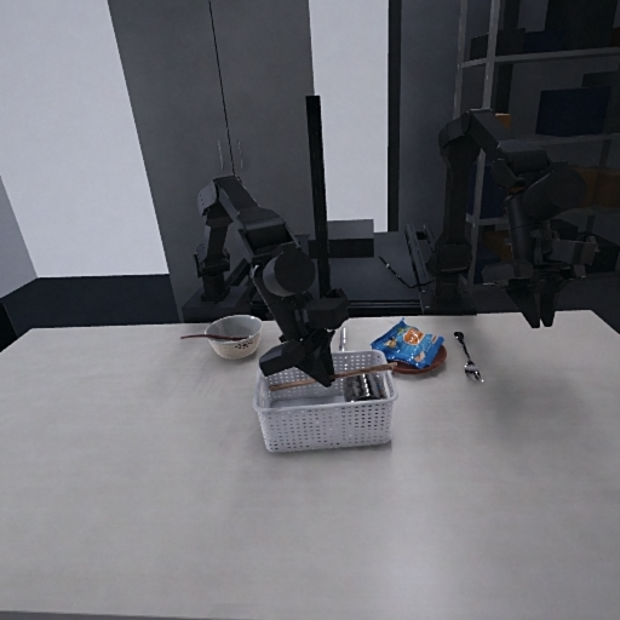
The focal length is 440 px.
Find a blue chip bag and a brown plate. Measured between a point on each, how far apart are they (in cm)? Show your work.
Blue chip bag: pixel (415, 343), depth ≈ 85.9 cm
Brown plate: pixel (436, 362), depth ≈ 85.3 cm
Offset in the image plane ≈ 5.4 cm
Depth offset = 85.9 - 85.3 = 0.6 cm
Distance = √(offset in the image plane² + depth offset²) = √(5.4² + 0.6²) = 5.4 cm
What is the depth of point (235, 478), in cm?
64.1
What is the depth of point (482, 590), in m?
0.47
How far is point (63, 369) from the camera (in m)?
0.96
